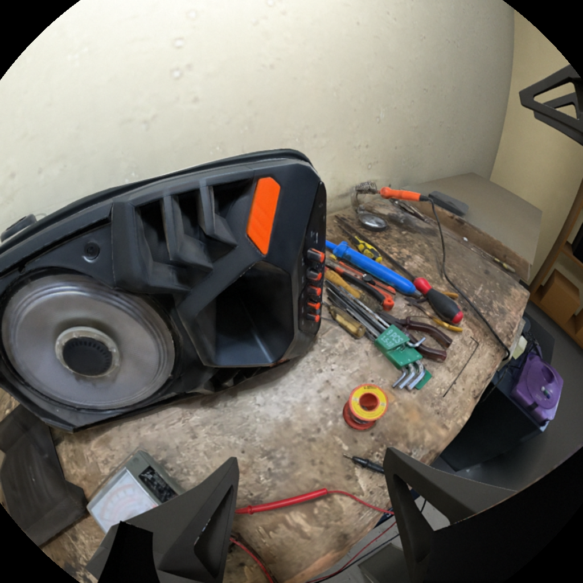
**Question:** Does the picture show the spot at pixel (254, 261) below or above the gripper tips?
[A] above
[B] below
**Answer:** A

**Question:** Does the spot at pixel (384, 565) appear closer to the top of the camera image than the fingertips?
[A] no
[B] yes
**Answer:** A

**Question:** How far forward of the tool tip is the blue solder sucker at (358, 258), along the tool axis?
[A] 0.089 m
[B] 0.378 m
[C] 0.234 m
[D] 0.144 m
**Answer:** B

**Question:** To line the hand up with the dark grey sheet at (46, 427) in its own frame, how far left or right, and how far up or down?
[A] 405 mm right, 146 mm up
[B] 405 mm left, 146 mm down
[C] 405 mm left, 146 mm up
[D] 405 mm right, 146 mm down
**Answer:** B

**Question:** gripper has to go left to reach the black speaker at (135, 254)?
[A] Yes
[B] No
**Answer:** A

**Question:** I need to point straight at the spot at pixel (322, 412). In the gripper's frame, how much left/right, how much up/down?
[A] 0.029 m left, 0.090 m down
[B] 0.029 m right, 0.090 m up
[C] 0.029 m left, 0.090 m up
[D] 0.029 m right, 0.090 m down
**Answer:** D

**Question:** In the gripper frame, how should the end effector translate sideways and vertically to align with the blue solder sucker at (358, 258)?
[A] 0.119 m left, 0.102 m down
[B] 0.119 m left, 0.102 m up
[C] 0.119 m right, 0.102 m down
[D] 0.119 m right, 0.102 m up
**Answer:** D

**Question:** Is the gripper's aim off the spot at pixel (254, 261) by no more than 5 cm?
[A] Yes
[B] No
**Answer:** B

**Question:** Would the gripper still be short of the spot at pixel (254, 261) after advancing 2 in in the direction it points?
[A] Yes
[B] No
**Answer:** A

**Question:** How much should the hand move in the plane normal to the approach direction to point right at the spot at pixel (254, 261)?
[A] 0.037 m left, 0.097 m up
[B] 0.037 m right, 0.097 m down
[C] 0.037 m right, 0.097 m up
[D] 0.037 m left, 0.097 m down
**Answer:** A

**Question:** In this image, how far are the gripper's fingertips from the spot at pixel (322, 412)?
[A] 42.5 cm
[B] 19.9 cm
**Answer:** B

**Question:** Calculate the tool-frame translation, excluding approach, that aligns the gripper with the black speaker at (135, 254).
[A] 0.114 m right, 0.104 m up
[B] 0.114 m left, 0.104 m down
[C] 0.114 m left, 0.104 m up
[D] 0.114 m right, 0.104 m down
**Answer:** C

